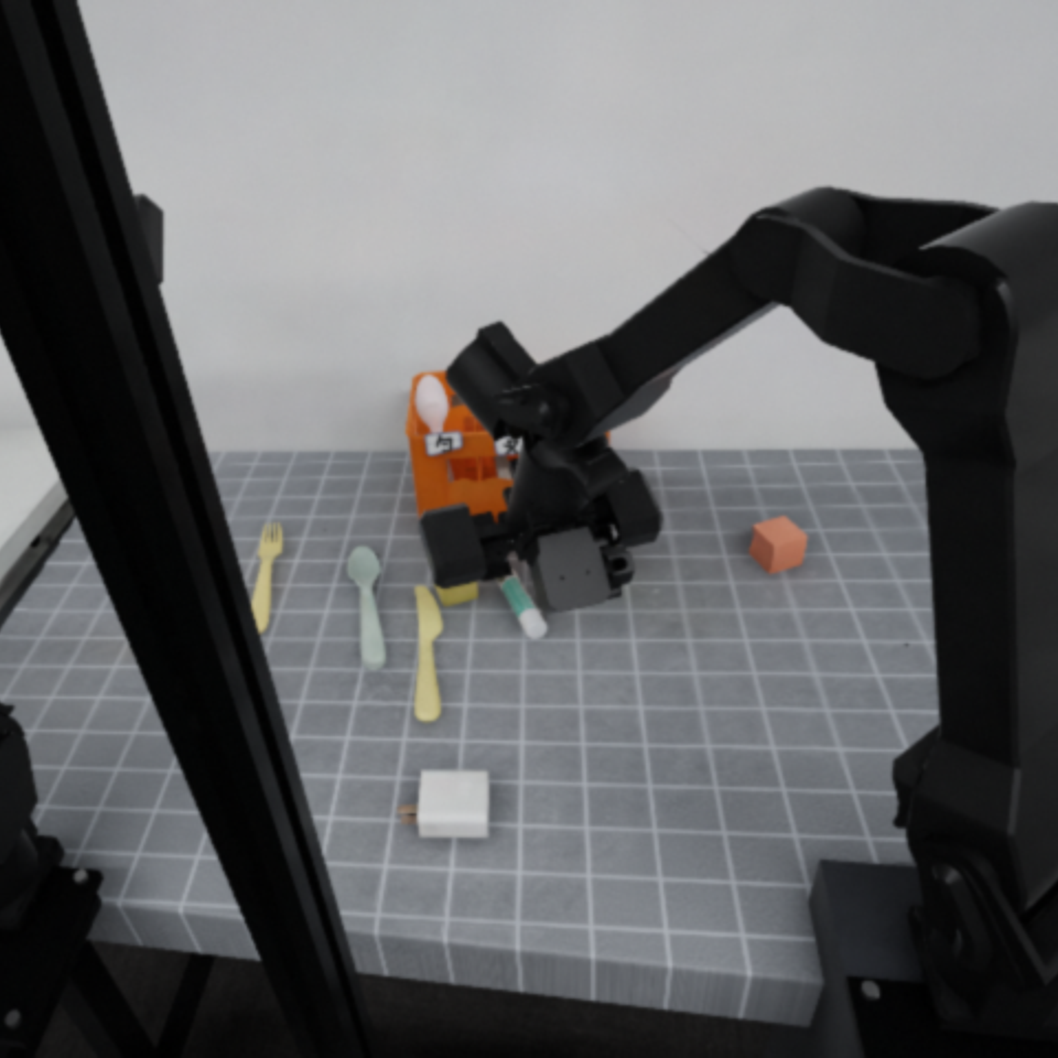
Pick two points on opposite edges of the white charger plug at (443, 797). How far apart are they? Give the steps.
Actual span ~ 4.8 cm
Edges: (443, 769), (443, 837)
Apparent span = 837 - 769 = 68 px
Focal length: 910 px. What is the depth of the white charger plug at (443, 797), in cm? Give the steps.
Depth = focal length * actual span / apparent span = 910 * 4.8 / 68 = 64.2 cm
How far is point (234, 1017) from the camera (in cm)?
130.6
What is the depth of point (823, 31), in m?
0.76
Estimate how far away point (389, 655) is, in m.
0.82
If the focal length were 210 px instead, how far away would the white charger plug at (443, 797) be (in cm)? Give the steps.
Depth = focal length * actual span / apparent span = 210 * 4.8 / 68 = 14.8 cm
